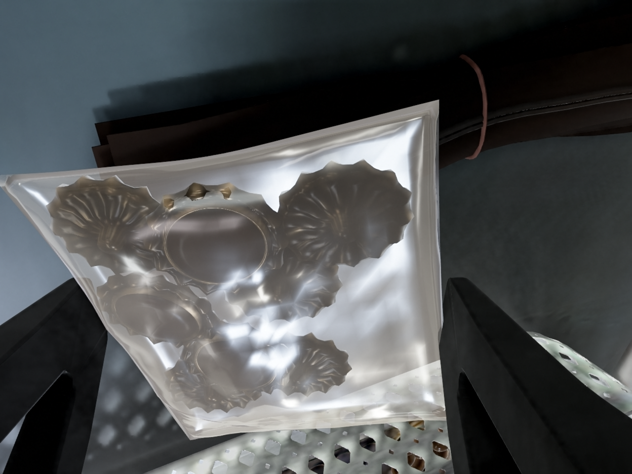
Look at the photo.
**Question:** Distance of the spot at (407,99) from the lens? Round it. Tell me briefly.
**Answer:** That's 7 inches.

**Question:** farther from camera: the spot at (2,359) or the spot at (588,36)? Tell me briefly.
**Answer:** Probably the spot at (588,36).

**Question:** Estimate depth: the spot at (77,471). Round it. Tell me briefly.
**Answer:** About 4 inches from the camera.

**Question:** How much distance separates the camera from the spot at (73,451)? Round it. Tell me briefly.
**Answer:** 3 inches from the camera.

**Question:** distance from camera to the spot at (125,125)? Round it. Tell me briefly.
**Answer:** I'd say 6 inches.

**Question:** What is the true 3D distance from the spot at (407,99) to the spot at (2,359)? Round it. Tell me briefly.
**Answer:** Looks like 5 inches.

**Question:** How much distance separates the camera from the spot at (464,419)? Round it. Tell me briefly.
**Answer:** 3 inches or so.

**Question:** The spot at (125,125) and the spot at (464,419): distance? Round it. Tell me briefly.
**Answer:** Looks like 4 inches.

